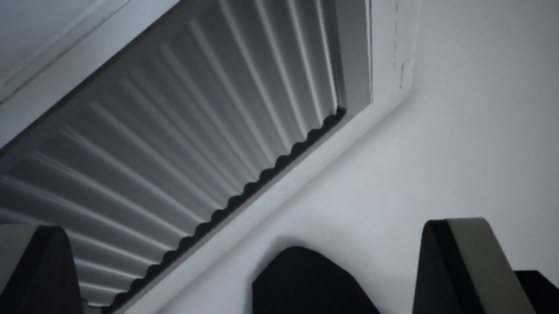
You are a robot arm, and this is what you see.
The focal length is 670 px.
Q: Which is the closer of the two, the point at (389, 57) or the point at (213, 308)?
A: The point at (389, 57)
Q: Estimate the distance between the camera and the point at (477, 283). Use cm.
A: 6.6 cm
Q: please estimate depth for the point at (516, 242)
Use cm.
A: 39.2 cm
Q: Next: the point at (442, 160) or the point at (376, 56), which is closer to the camera?
A: The point at (376, 56)
Q: The point at (376, 56) to the point at (477, 283), how far in cm?
A: 26.4 cm
Q: If I'm looking through this camera, how far away is the point at (5, 40) in cm?
A: 14.5 cm
